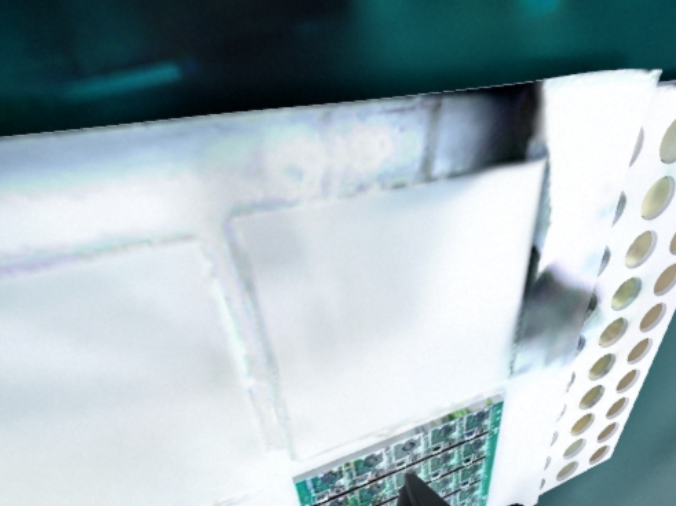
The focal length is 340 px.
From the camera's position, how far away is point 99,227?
9.5cm

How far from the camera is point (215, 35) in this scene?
0.099 meters

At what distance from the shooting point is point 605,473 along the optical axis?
32.6 centimetres

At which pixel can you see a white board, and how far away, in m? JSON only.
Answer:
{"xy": [658, 193], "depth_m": 0.155}

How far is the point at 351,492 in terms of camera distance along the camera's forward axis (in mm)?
171

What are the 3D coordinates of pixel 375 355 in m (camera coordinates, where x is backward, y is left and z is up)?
(-0.141, -0.017, -0.043)

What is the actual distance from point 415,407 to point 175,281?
0.123 metres

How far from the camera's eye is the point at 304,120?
0.304 ft

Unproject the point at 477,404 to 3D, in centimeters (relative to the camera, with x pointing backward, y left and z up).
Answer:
(-17.5, -7.5, -8.1)

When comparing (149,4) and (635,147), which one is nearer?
(149,4)

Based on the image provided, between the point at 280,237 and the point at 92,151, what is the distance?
1.92 inches

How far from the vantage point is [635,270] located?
0.565 ft

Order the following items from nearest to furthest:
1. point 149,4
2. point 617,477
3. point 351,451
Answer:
point 149,4
point 351,451
point 617,477

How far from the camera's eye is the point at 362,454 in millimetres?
162

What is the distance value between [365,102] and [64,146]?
71 mm

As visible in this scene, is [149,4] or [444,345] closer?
[149,4]

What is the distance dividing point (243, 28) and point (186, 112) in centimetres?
2.9

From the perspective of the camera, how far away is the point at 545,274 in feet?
0.492
